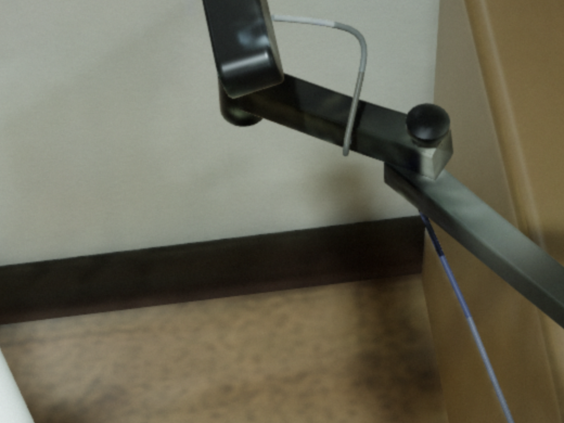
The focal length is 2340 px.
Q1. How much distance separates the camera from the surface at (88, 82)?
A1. Approx. 7.6 feet

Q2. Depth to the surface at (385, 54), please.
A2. Approx. 7.7 feet

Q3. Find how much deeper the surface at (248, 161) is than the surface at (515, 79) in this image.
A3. Approx. 1.7 feet

